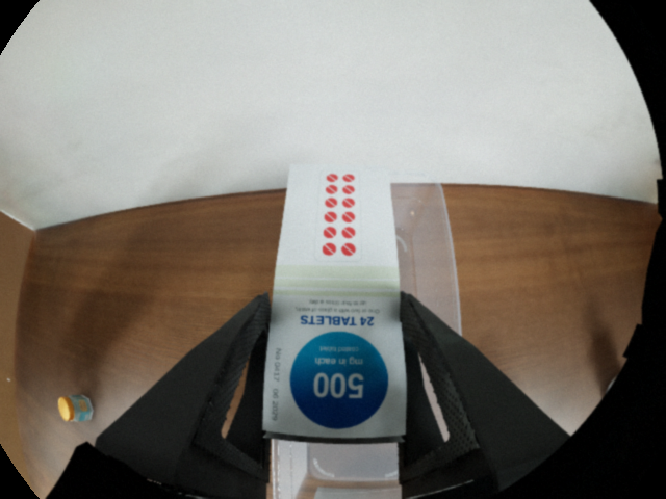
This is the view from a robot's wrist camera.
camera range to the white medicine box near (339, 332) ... 89 mm
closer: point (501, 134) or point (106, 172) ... Point (501, 134)
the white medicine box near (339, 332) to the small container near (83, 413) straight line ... 465 mm
